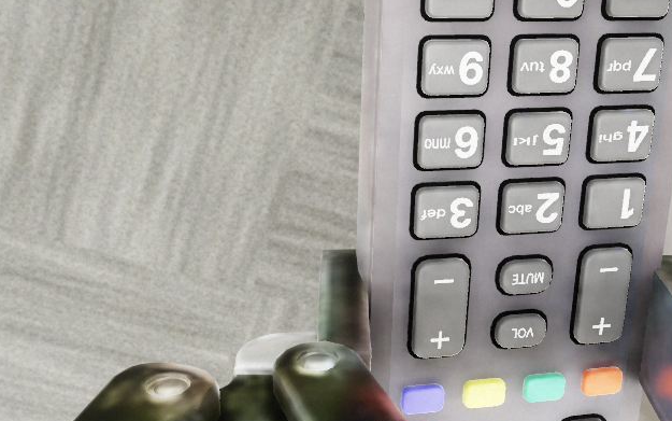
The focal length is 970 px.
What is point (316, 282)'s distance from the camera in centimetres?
115.9

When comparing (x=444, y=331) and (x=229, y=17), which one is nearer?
(x=444, y=331)

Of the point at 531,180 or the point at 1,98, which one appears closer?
the point at 531,180

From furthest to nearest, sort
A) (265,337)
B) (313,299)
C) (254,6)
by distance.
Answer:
1. (313,299)
2. (254,6)
3. (265,337)

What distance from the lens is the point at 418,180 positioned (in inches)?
5.70

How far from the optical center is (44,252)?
3.640ft

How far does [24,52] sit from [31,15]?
40 mm

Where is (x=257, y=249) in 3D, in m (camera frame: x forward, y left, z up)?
(1.135, 0.092, -0.045)

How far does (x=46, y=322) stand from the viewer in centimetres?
114.3

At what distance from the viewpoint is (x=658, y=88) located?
149 millimetres

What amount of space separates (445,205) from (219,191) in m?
0.970

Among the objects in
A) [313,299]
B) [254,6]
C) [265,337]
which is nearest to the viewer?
[265,337]

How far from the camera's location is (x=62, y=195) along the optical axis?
108.6 centimetres

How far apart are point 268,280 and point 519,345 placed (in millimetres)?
1003

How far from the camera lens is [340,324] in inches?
5.53

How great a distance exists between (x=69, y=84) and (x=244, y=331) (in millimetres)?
357

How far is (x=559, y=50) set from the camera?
0.464 ft

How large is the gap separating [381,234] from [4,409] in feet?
3.735

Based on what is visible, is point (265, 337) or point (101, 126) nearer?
point (265, 337)

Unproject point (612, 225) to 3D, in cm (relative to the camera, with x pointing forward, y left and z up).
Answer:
(15.3, -4.4, -0.2)

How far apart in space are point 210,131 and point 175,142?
0.040 metres

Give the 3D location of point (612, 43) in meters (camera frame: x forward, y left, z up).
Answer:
(0.143, -0.041, 0.025)

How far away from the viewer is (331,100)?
3.532 ft
